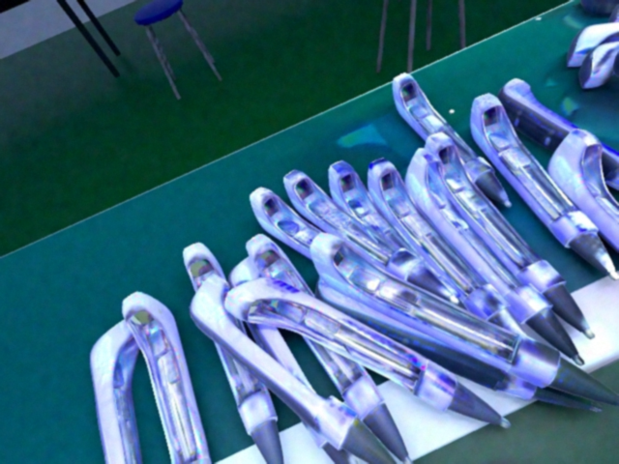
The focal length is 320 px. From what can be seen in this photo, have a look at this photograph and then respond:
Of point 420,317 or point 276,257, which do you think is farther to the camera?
point 276,257

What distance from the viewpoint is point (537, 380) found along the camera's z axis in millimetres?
165

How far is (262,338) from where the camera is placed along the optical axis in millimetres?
223

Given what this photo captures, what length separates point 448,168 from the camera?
0.942ft

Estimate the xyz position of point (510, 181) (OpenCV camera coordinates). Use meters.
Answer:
(0.171, -0.043, 0.270)

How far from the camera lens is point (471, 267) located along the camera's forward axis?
0.229 m

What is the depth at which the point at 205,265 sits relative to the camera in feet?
0.945

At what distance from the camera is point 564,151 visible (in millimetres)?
246

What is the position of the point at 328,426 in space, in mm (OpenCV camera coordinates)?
(10, 106, 172)

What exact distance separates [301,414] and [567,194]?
0.249 meters

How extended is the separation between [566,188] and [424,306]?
0.152 metres

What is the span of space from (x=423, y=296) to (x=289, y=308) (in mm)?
91

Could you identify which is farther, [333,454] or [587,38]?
[587,38]

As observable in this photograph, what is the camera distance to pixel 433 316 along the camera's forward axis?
0.640 feet

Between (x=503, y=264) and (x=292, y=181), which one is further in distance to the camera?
(x=292, y=181)

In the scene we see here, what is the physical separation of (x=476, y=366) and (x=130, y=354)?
264 mm

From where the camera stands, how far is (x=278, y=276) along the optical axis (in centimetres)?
26.0

